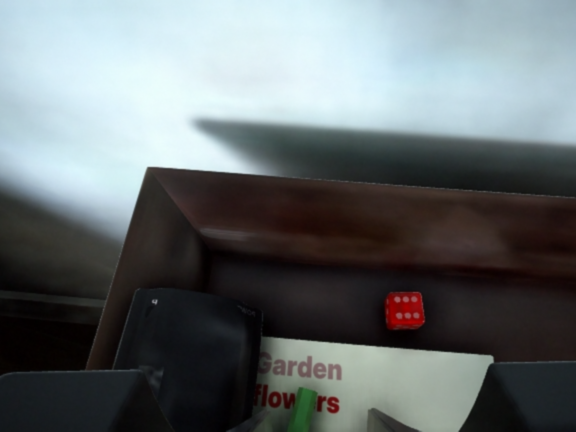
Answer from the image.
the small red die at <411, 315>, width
That'd be about 0.016 m.
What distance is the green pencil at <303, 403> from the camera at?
Maybe 0.161 m.
